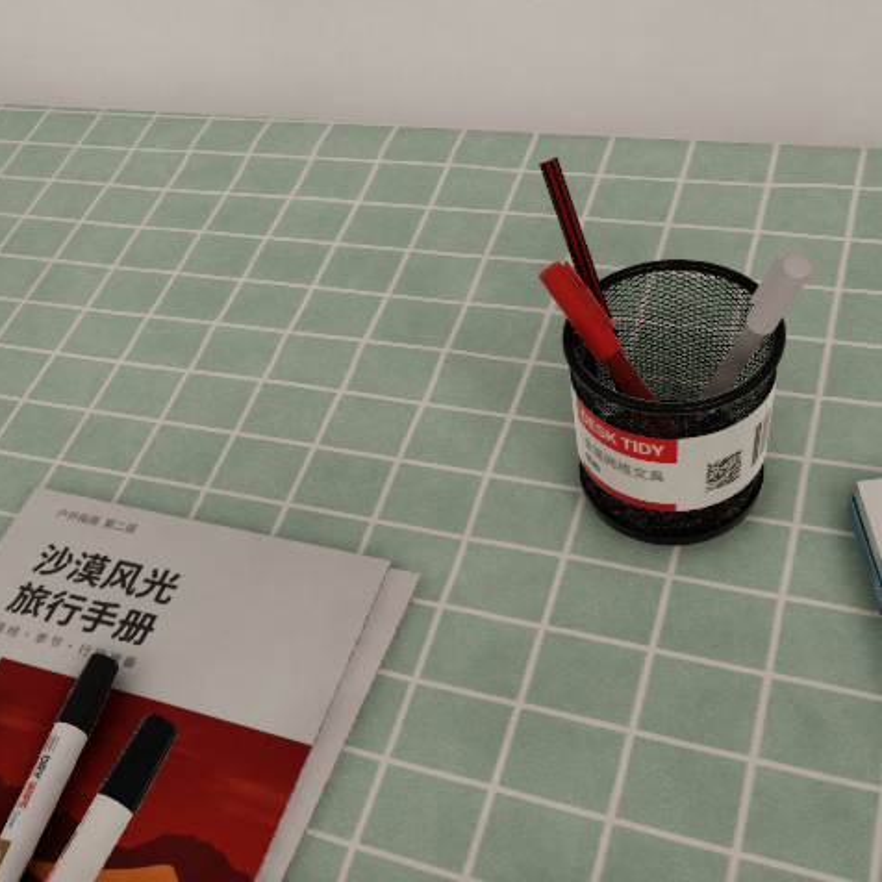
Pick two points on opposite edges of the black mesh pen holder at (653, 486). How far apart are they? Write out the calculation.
Real size ~ 12.6 cm
Edge pixels: (641, 540), (686, 259)
Size in the image = sqrt((686 - 641)**2 + (540 - 259)**2) = 285 px
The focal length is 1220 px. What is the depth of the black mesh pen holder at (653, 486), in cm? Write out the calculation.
Depth = focal length * real size / size in the image = 1220 * 12.6 / 285 = 53.9 cm
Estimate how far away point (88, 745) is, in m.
0.544
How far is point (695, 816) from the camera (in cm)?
46.9
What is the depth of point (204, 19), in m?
0.802
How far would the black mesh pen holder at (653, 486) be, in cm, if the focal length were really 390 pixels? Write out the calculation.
Depth = focal length * real size / size in the image = 390 * 12.6 / 285 = 17.2 cm
